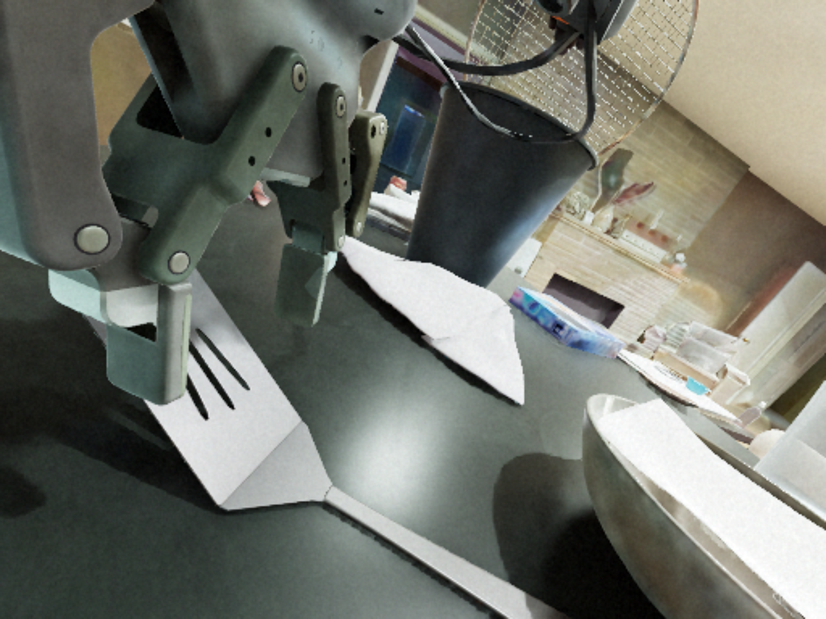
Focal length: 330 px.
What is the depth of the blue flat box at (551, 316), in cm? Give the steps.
Real span ≈ 21.9 cm
Edge pixels: (513, 292), (615, 357)
Span in pixels = √((615 − 513)² + (357 − 292)²) = 121 px
Distance = focal length × real span / span in pixels = 330 × 21.9 / 121 = 59.7 cm
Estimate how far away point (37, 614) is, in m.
0.081
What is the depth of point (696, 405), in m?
0.501
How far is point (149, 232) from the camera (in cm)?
7.4
